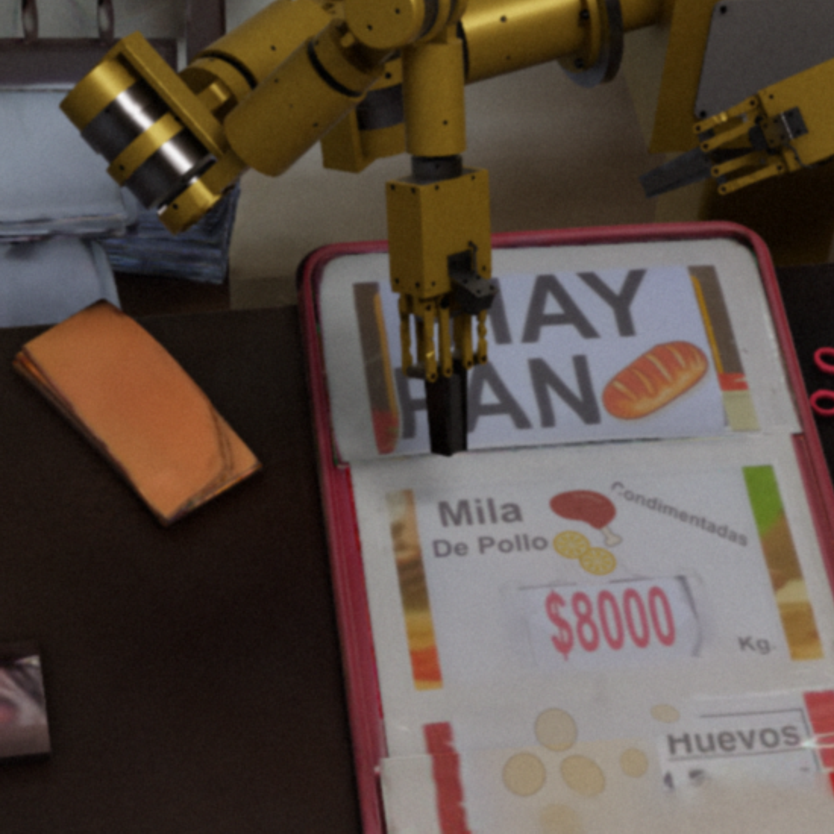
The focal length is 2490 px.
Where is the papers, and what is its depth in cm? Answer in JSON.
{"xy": [97, 223], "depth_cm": 267.5}
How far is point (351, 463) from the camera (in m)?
2.21
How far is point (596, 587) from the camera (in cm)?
214.8
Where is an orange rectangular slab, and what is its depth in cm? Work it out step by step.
Location: (112, 391)
Edges: (95, 451), (183, 368)
Size in pixels = √((183 − 95)² + (451 − 368)²) = 121 px
Physical size ≈ 11.1 cm
Depth = focal length × physical size / size in pixels = 2490 × 11.1 / 121 = 228.4 cm
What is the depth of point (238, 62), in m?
2.14
